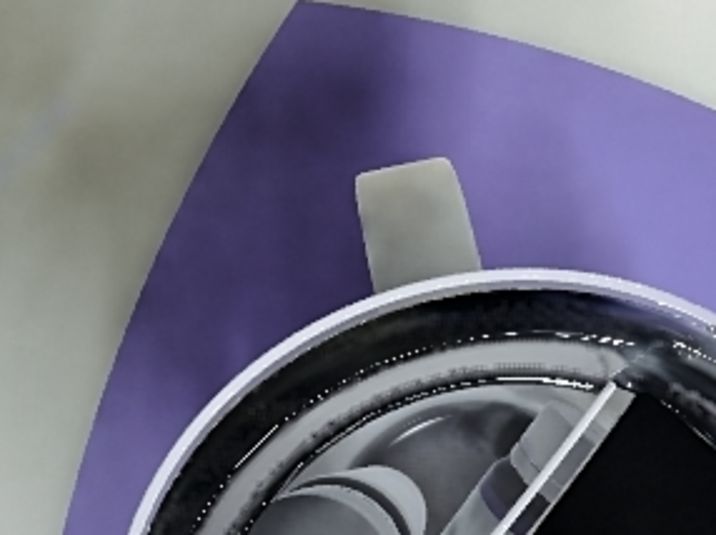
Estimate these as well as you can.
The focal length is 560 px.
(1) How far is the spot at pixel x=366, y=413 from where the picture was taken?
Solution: roughly 5.9 cm
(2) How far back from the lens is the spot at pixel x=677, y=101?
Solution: roughly 16.6 cm
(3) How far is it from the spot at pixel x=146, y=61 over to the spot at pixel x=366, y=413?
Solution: roughly 19.8 cm
